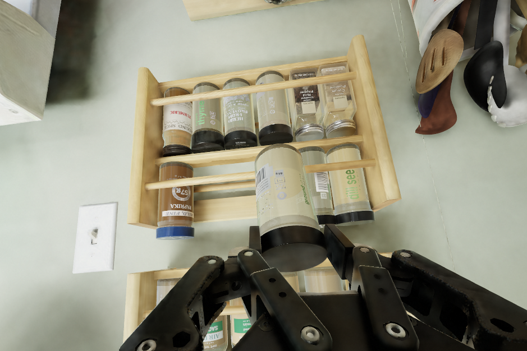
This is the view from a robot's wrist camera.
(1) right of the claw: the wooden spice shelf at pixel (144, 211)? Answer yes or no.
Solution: no
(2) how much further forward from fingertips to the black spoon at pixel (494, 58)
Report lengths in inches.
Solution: approx. 8.1in
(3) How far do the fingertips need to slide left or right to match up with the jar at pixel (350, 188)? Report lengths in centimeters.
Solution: 9.8cm to the right
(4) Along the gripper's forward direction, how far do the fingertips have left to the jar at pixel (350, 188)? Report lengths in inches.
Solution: approx. 4.8in
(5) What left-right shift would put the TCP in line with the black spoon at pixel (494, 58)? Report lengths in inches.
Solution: 12.9in to the right
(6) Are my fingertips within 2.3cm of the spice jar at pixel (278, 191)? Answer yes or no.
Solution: no
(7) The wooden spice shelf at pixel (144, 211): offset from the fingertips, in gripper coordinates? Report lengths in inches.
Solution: 6.5in to the left, then 0.9in down, then 5.0in forward
